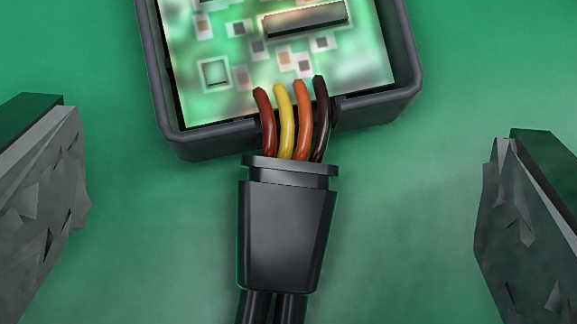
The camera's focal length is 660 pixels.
Estimate how far from the lens the spot at (0, 1) is. No need to be exact. Don't use digits.
ten centimetres
Estimate the camera's range to the spot at (162, 50). No need to be exact. Don't use digits.
ten centimetres
Estimate the camera's range to the spot at (362, 250). No need to be exact. Don't use digits.
ten centimetres
From the camera, how far is the spot at (57, 90)? No need to be exact. Don't use digits.
ten centimetres
How far is the spot at (135, 32) from where the picture was taken? No need to be exact. Don't use digits.
ten centimetres
What is the depth value of the spot at (229, 245)? No need to be exact. Don't use digits.
ten centimetres
what is distance between the spot at (349, 230) and the spot at (57, 90)
No need to be exact. Don't use digits.
five centimetres
